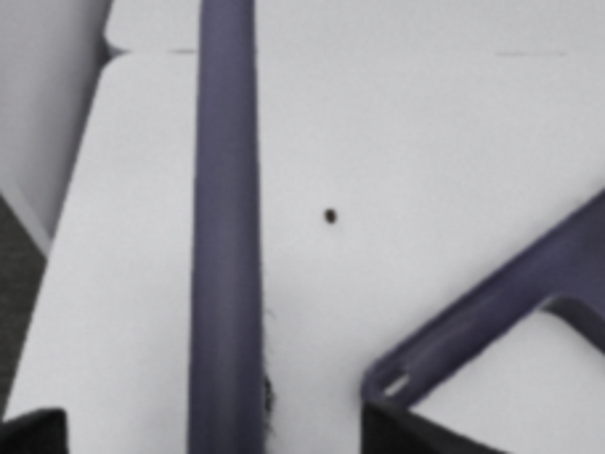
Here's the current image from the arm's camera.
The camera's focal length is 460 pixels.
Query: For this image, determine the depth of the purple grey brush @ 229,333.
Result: Roughly 0.162 metres
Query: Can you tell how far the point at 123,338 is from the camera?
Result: Roughly 0.267 metres
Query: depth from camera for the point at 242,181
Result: Roughly 0.189 metres
